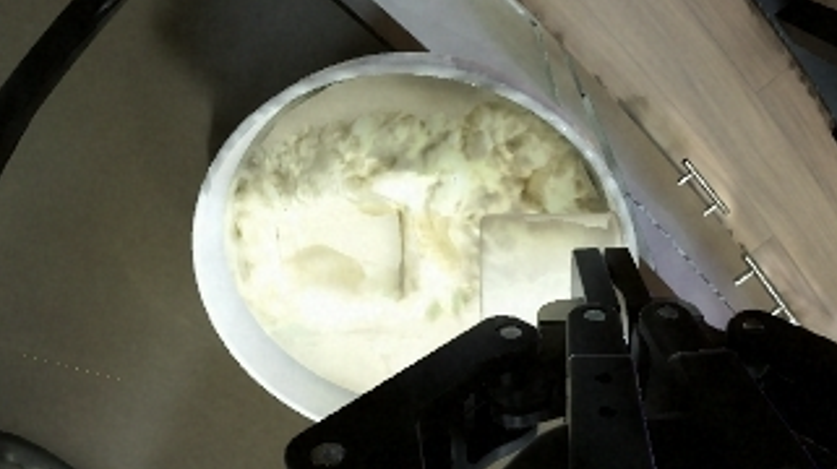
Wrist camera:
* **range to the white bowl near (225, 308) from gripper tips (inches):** 5.9
